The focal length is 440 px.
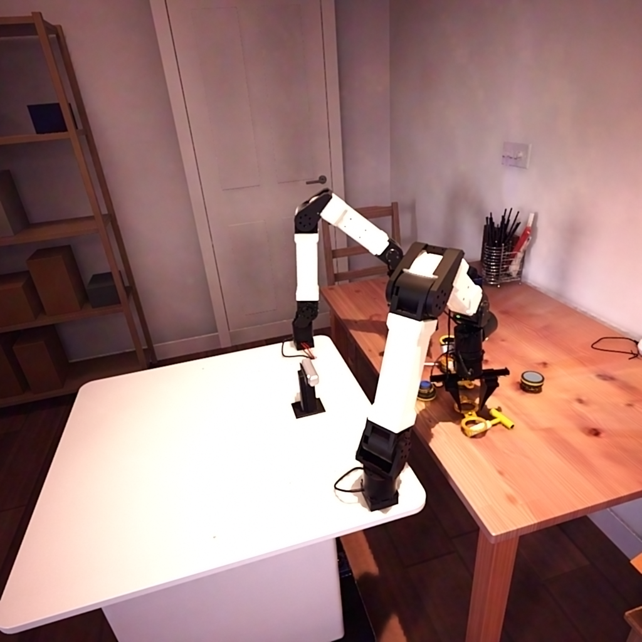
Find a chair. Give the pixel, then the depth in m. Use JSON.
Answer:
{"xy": [372, 270], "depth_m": 2.377}

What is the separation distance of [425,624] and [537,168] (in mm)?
1517

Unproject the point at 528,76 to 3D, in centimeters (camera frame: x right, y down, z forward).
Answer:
(70.4, -82.7, 150.2)

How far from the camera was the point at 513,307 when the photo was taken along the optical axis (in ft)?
4.912

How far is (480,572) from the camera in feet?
3.011

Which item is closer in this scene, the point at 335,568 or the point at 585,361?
the point at 335,568

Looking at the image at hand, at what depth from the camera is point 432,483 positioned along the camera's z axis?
1.791 m

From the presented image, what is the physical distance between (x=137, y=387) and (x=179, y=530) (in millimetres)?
523

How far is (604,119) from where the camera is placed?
4.132 ft

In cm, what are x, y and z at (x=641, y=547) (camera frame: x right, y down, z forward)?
(100.8, 71.1, 139.4)

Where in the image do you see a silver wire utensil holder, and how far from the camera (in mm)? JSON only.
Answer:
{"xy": [499, 274], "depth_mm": 1625}

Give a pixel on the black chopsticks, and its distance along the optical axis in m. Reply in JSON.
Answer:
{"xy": [491, 224], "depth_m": 1.618}

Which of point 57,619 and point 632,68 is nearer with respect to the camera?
point 57,619

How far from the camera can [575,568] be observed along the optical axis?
4.726ft

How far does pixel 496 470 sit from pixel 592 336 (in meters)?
0.657

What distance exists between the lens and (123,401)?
1152 mm

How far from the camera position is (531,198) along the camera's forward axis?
1598 millimetres

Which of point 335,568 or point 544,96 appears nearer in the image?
point 335,568

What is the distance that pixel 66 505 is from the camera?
0.860 metres

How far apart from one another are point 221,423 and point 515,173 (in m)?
1.386
